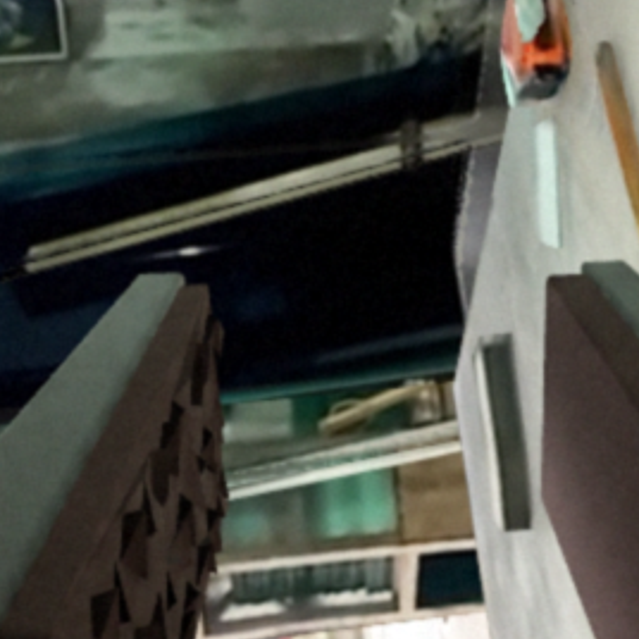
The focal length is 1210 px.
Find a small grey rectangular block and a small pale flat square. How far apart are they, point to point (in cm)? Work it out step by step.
Small grey rectangular block: pixel (506, 408), depth ≈ 105.6 cm
Small pale flat square: pixel (547, 158), depth ≈ 85.5 cm
Offset in the image plane ≈ 17.9 cm
Depth offset = 105.6 - 85.5 = 20.1 cm
Total distance = sqrt(offset in the image plane^2 + depth offset^2) = sqrt(17.9^2 + 20.1^2) = 26.9 cm
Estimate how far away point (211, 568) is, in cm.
8.4
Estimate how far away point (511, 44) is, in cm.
79.9
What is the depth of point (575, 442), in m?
0.08
